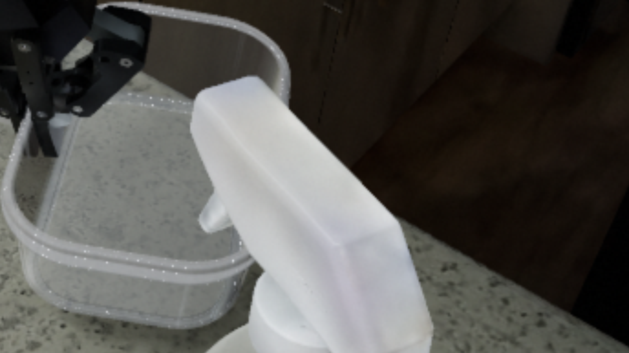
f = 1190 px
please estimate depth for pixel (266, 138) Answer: Approx. 316 millimetres
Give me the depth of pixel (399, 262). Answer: Approx. 303 millimetres
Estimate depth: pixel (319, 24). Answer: Approx. 1401 millimetres
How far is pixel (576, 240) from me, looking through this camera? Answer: Approx. 1925 millimetres
